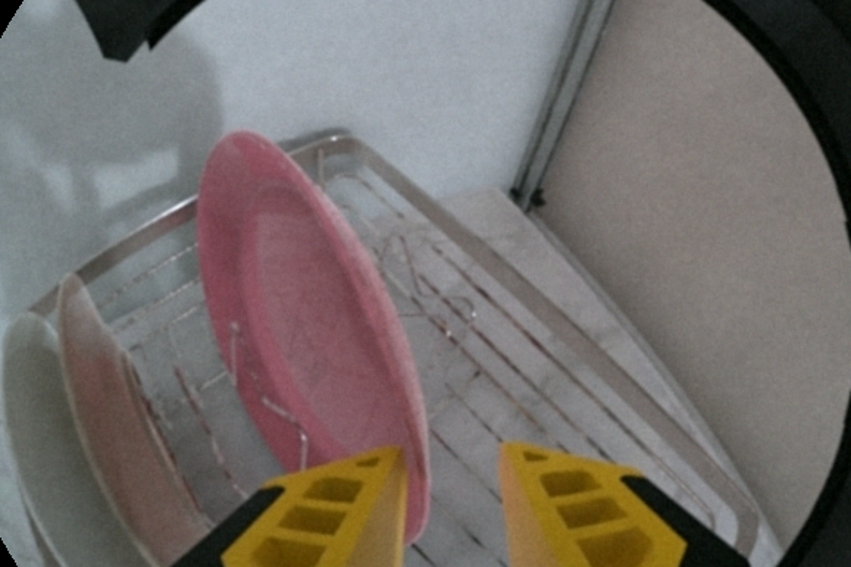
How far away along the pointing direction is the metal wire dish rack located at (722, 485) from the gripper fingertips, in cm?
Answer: 2.3
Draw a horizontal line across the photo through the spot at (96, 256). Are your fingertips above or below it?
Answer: Below.
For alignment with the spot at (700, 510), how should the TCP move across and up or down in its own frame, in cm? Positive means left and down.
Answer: [-23.2, 19.9]
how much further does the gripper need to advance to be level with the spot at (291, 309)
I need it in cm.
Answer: 7.2
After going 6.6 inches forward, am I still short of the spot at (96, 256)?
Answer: No.
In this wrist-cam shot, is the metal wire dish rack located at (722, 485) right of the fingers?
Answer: Yes.
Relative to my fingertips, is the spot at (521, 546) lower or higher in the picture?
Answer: Lower.
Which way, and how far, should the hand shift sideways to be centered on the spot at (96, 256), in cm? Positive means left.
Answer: 22.2
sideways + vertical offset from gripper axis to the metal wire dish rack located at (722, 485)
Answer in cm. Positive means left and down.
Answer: [-15.4, 7.9]
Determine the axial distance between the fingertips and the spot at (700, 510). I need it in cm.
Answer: 7.4
